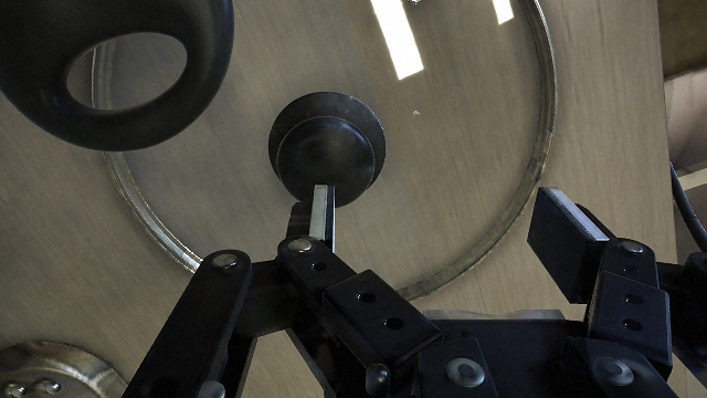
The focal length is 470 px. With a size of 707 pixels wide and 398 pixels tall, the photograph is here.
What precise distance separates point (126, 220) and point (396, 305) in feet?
0.801

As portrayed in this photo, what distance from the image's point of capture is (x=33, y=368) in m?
0.313

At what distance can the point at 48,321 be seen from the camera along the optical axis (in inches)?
12.65

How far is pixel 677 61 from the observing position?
1.181 meters

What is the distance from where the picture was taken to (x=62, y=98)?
150 mm

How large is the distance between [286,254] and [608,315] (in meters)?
0.072

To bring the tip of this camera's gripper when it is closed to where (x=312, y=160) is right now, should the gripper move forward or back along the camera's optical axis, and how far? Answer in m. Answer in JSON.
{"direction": "forward", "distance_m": 0.034}

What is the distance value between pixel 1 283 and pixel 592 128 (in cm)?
38.1

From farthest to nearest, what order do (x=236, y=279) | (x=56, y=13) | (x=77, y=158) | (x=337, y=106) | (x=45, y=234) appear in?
1. (x=45, y=234)
2. (x=77, y=158)
3. (x=337, y=106)
4. (x=56, y=13)
5. (x=236, y=279)

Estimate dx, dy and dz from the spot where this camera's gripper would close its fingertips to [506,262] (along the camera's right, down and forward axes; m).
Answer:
(0.072, 0.040, 0.133)

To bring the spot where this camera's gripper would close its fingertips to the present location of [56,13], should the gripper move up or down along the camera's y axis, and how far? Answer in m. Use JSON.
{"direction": "up", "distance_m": 0.054}

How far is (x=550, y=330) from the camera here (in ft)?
0.318

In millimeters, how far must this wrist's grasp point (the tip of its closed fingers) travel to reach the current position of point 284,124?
90

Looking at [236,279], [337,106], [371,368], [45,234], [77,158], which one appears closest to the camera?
[371,368]

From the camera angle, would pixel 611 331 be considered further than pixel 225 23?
No

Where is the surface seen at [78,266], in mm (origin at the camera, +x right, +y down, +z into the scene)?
(-177, 44, 302)

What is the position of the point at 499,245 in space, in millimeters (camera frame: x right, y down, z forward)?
(94, 30, 301)

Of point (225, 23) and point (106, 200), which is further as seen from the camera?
point (106, 200)

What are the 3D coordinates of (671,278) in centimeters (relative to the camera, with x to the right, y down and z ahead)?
(8.2, 2.0, 12.1)

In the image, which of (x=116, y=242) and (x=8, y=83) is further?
(x=116, y=242)

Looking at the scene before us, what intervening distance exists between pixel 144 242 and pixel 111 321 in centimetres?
7.1

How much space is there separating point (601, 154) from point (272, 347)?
250 mm

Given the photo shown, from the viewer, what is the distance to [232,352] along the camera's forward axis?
114mm

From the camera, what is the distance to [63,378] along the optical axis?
318 mm

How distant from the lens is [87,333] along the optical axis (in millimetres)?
326

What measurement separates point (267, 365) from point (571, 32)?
0.290 metres

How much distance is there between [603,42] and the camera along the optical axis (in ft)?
0.809
